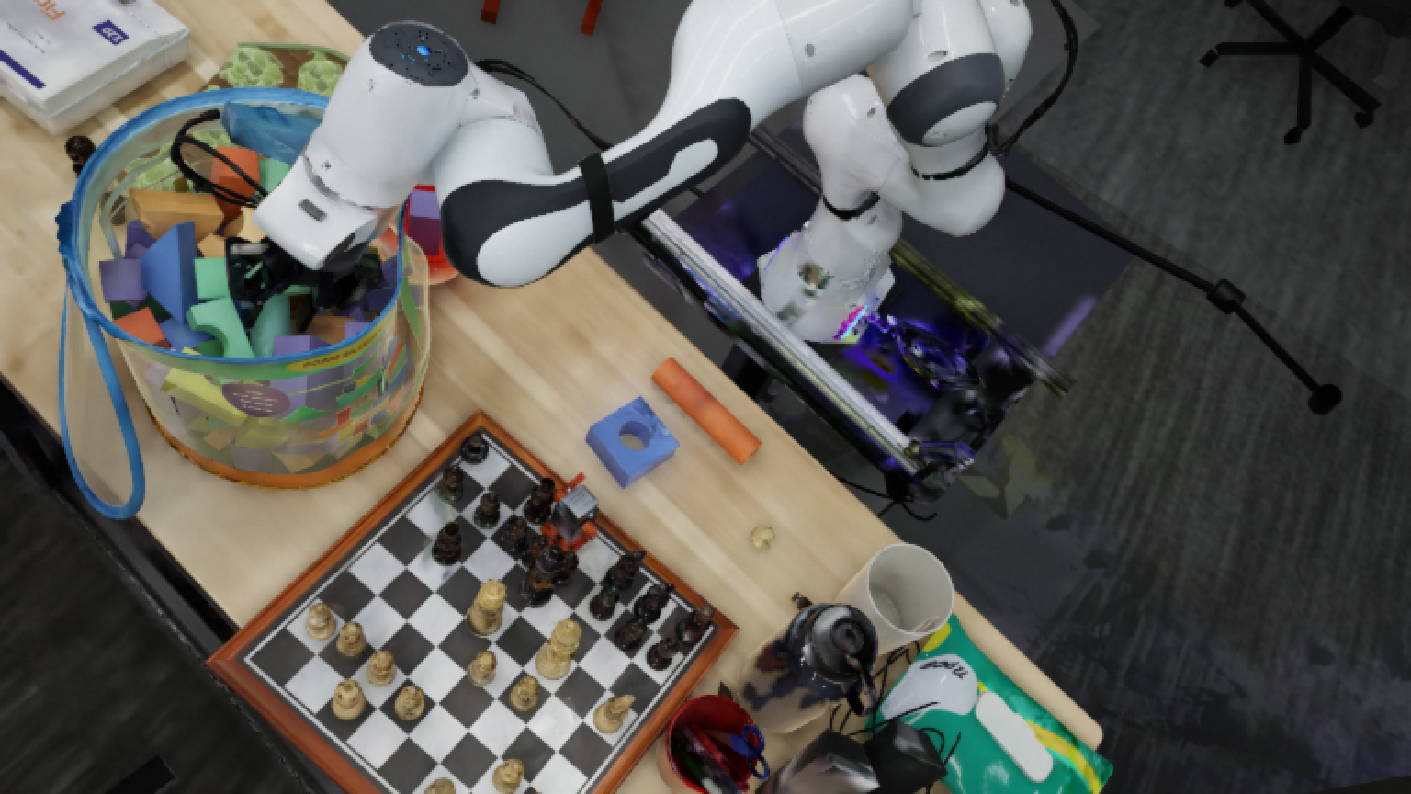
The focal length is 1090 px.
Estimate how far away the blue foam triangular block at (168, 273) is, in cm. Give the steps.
Real span ≈ 7.5 cm
Edges: (166, 233), (171, 316)
Span in the image = √((171 − 166)² + (316 − 233)²) = 83 px
Depth = focal length × real span ÷ span in the image = 1090 × 7.5 ÷ 83 = 98.5 cm
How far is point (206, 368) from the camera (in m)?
0.901
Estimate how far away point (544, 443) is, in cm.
123.7
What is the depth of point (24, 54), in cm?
121.1
